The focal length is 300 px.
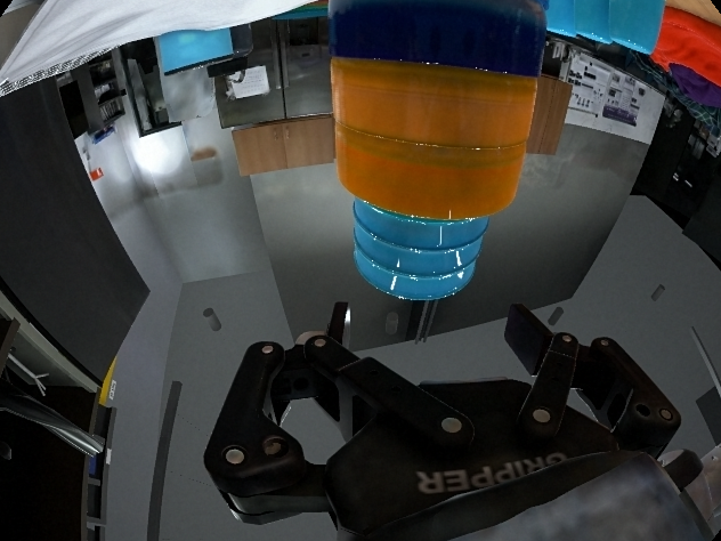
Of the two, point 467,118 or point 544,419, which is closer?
point 544,419

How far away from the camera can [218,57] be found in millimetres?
252

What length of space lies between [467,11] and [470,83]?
0.89 inches

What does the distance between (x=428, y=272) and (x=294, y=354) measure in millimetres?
73

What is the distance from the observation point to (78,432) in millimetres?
50

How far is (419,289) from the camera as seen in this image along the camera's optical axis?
15.0 centimetres

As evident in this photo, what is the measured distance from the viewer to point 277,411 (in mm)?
101

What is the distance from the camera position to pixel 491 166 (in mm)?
95

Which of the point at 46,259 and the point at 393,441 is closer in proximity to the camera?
the point at 393,441

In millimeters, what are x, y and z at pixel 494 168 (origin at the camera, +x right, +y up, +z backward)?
(47, 36, -96)

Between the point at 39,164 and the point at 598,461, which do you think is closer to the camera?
the point at 598,461

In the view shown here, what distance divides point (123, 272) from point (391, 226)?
103.8cm

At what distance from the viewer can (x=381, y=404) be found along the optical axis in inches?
2.87

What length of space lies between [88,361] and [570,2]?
51.98 inches

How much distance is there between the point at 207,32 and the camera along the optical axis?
224 mm

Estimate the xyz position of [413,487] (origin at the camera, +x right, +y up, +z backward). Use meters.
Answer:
(0.011, -0.046, -0.053)

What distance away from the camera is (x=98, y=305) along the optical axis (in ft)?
2.234
